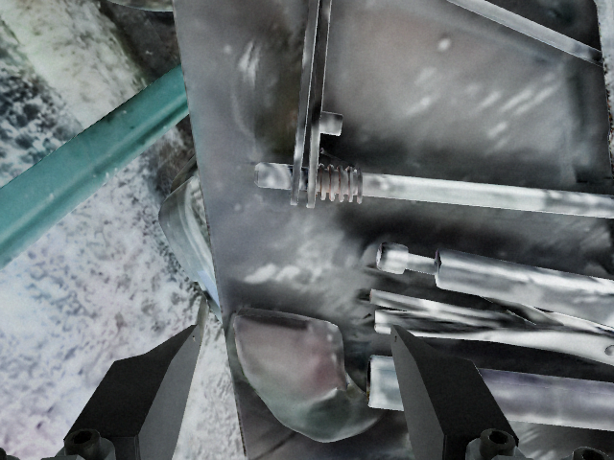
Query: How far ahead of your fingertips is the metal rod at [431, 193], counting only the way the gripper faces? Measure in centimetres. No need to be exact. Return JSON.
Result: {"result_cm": 10}
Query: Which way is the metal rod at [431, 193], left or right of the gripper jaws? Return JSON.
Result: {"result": "right"}
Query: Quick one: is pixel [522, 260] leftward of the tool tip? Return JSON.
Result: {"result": false}
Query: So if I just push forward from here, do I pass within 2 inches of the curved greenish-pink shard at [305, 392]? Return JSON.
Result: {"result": false}
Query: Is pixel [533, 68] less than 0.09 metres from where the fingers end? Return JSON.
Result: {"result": false}
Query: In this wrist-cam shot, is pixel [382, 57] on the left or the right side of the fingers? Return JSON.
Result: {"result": "right"}
